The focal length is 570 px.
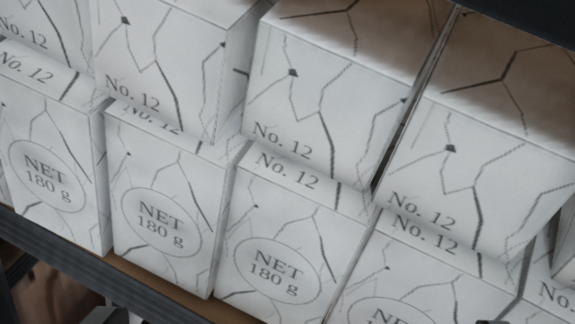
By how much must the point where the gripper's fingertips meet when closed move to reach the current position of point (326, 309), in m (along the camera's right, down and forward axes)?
(0.021, 0.046, 0.208)

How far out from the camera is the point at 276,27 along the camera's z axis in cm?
25.9

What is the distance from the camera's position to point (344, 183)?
30.3 cm

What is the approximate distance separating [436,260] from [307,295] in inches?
3.87

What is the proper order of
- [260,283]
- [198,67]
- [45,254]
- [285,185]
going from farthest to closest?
1. [45,254]
2. [260,283]
3. [285,185]
4. [198,67]

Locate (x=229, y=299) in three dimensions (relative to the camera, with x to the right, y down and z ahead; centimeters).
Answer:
(-4.0, 9.6, 39.6)

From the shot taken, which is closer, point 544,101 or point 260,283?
point 544,101

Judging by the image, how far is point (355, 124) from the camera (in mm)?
274

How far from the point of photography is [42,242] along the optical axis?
1.413 feet

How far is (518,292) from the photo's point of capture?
28.2 centimetres

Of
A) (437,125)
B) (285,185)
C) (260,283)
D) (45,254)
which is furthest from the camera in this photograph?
(45,254)

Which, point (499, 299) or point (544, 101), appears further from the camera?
point (499, 299)

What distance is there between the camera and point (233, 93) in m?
0.295

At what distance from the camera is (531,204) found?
0.257 metres

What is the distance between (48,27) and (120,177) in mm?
94

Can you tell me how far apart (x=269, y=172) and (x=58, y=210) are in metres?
0.172

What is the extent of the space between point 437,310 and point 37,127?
0.250 metres

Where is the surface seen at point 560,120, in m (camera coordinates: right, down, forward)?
(0.121, -0.018, 0.251)

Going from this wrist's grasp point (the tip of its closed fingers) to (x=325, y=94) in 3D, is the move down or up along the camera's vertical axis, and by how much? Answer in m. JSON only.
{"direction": "up", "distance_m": 0.078}

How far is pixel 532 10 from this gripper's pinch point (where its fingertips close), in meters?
0.115

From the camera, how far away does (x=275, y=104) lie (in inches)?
11.37

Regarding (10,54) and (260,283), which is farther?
(260,283)

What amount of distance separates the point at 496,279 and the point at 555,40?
14.9cm

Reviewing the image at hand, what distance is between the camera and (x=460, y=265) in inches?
11.14

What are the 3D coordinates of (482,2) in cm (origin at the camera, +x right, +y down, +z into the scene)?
(5.8, -4.8, 17.1)

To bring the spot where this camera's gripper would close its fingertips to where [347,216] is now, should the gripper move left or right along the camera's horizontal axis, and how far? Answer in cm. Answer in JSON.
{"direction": "right", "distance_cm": 2.7}

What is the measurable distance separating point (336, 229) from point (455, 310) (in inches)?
3.04
